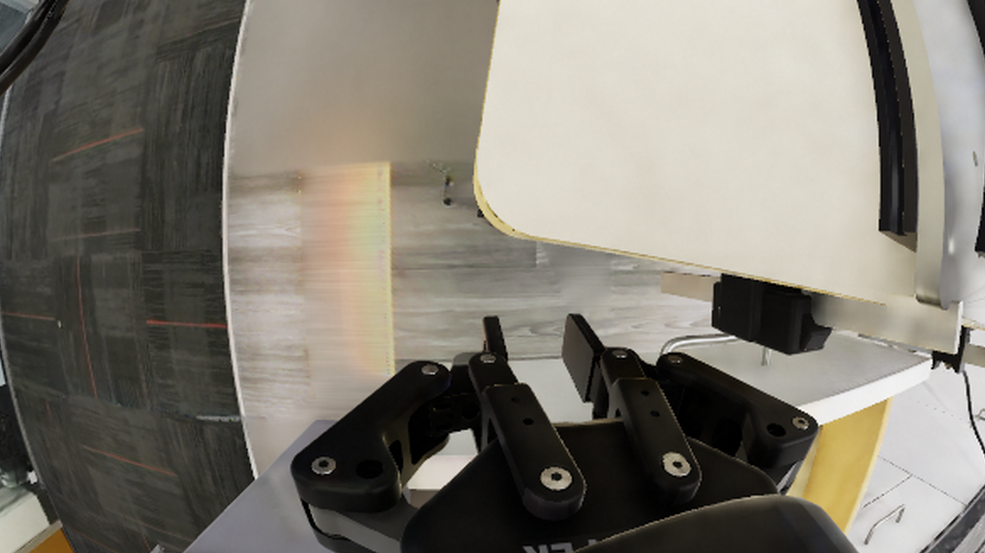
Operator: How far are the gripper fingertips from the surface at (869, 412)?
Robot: approx. 0.36 meters
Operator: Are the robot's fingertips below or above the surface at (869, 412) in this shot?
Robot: above
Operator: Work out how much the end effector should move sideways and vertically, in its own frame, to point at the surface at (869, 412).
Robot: right by 0.34 meters / down by 0.12 meters
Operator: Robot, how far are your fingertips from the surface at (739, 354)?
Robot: approx. 0.25 meters
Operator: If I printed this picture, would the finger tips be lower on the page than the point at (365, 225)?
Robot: yes
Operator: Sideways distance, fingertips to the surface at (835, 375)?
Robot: right by 0.25 meters
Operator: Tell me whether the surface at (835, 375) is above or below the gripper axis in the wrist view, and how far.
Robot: down by 0.06 meters
